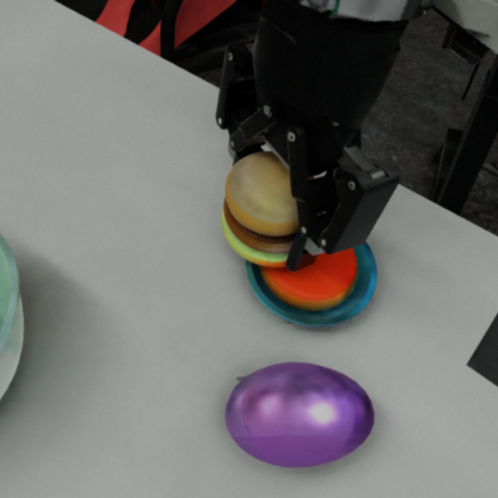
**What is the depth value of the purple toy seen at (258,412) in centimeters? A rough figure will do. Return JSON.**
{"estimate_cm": 31}

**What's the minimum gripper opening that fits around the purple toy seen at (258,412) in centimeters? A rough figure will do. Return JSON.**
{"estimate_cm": 6}

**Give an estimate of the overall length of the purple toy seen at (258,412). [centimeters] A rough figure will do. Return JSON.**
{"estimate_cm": 9}

